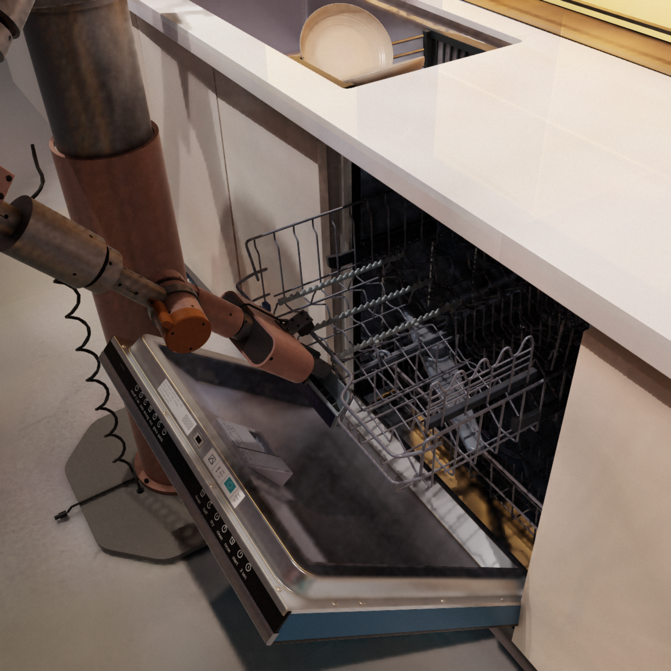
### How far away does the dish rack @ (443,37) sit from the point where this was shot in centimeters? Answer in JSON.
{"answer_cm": 158.1}

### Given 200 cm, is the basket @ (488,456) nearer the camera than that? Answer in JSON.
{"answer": true}

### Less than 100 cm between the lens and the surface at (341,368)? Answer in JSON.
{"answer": false}

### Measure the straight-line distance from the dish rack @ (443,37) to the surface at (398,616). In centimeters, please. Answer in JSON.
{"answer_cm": 115.2}

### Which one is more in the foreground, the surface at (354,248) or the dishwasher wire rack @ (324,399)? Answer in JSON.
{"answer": "dishwasher wire rack @ (324,399)"}

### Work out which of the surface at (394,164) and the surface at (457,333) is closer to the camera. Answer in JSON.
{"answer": "surface at (394,164)"}

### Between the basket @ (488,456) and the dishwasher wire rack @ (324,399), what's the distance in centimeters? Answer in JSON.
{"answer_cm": 36.8}

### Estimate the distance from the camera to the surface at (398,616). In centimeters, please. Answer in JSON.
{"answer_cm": 101.2}

